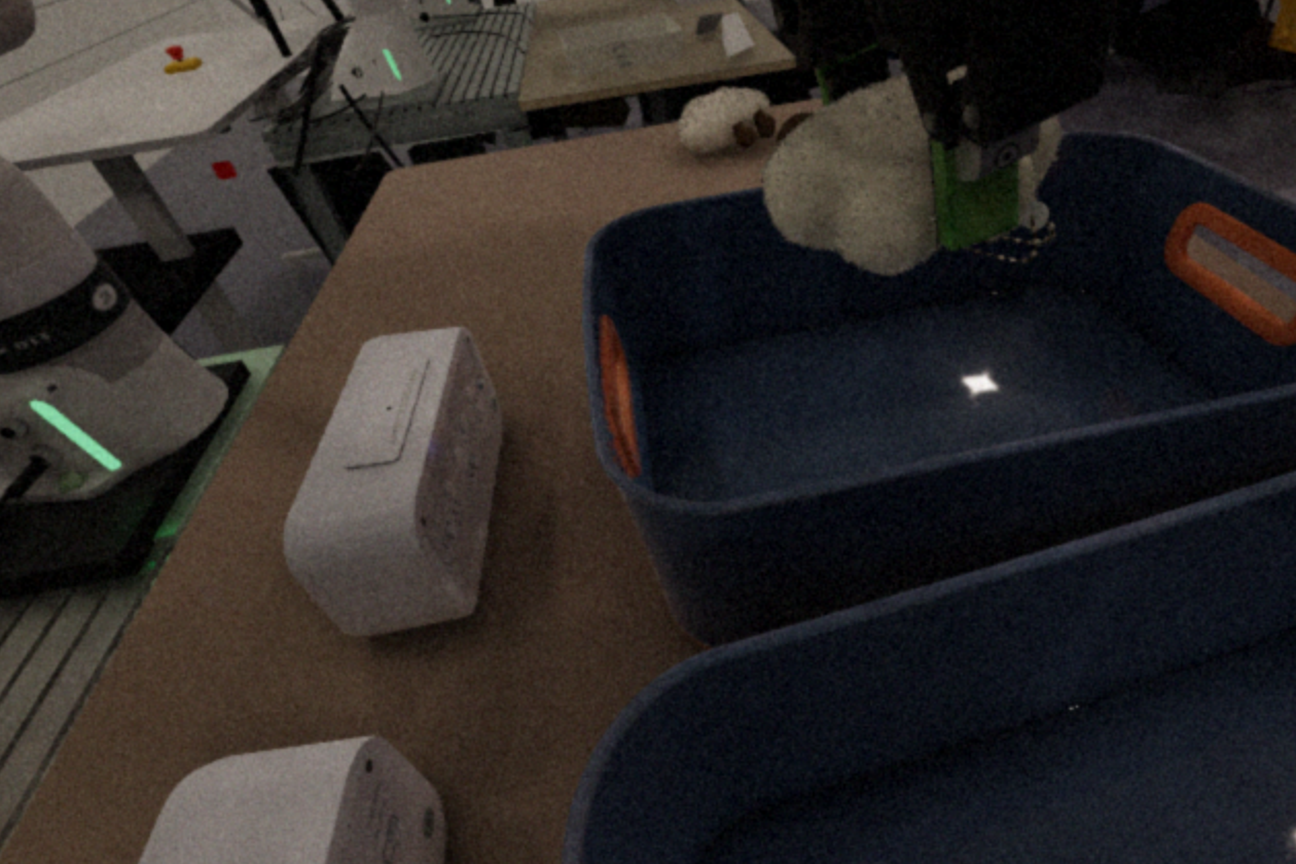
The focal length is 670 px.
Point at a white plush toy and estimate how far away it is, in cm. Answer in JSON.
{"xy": [881, 208], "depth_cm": 19.4}
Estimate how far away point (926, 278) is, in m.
0.38
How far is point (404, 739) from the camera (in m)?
0.24
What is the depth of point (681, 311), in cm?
36.5
